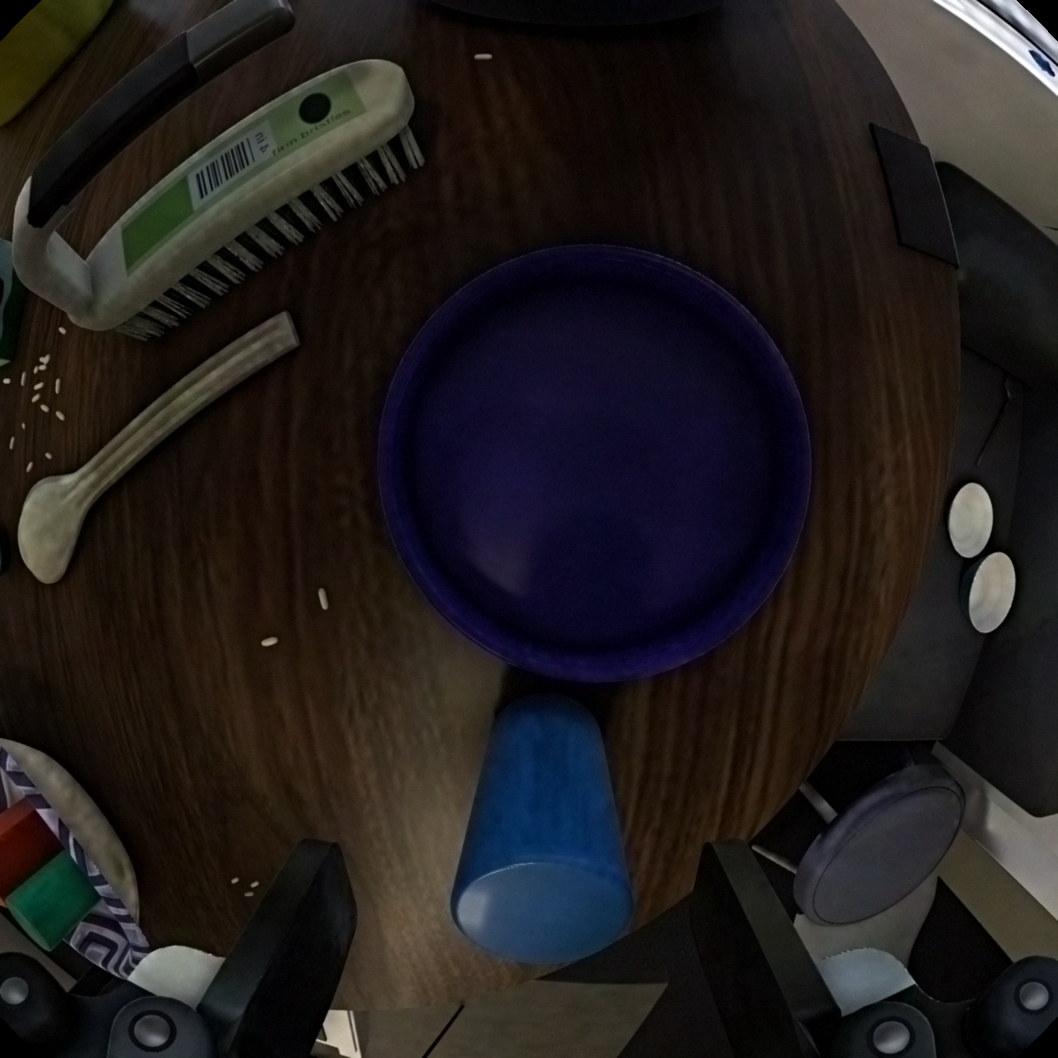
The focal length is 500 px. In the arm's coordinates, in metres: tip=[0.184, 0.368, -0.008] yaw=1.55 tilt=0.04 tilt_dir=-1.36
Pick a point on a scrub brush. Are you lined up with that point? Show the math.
Scrub brush: at (298, 138)
Where the gripper would land: (532, 736)
Offset right in the image: about -0.051 m
Offset up in the image: about 0.145 m
Image right, in the arm's axes = (cos(yaw), sin(yaw)) = (cos(1.55), sin(1.55)) = (0.021, 1.000)
Image up, in the arm's axes = (-sin(yaw), cos(yaw)) = (-1.000, 0.021)
Move = offset right * image right + offset up * image up = -0.051 * (0.021, 1.000) + 0.145 * (-1.000, 0.021) = (-0.146, -0.048) m
Goal = tip + move = (0.184, 0.368) + (-0.146, -0.048) = (0.038, 0.320) m
Distance to move = sqrt((-0.146)^2 + (-0.048)^2) = 0.154 m
Lined up (within 0.02 m)? 0.154 >= 0.02, so no
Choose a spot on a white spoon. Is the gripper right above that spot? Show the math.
White spoon: at (43, 538)
Where the gripper would land: (532, 736)
Offset right in the image: about -0.168 m
Offset up in the image: about 0.052 m
Image right, in the arm's axes = (cos(yaw), sin(yaw)) = (cos(1.55), sin(1.55)) = (0.021, 1.000)
Image up, in the arm's axes = (-sin(yaw), cos(yaw)) = (-1.000, 0.021)
Move = offset right * image right + offset up * image up = -0.168 * (0.021, 1.000) + 0.052 * (-1.000, 0.021) = (-0.056, -0.167) m
Goal = tip + move = (0.184, 0.368) + (-0.056, -0.167) = (0.128, 0.201) m
Distance to move = sqrt((-0.056)^2 + (-0.167)^2) = 0.176 m
Lined up (within 0.02 m)? 0.176 >= 0.02, so no
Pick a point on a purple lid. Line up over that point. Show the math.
Purple lid: at (669, 512)
Where the gripper would land: (532, 736)
Offset right in the image: about 0.032 m
Offset up in the image: about 0.059 m
Image right, in the arm's axes = (cos(yaw), sin(yaw)) = (cos(1.55), sin(1.55)) = (0.021, 1.000)
Image up, in the arm's axes = (-sin(yaw), cos(yaw)) = (-1.000, 0.021)
Move = offset right * image right + offset up * image up = 0.032 * (0.021, 1.000) + 0.059 * (-1.000, 0.021) = (-0.058, 0.033) m
Goal = tip + move = (0.184, 0.368) + (-0.058, 0.033) = (0.126, 0.401) m
Distance to move = sqrt((-0.058)^2 + 0.033^2) = 0.067 m
Already lined up (within 0.02 m)? 0.067 >= 0.02, so no
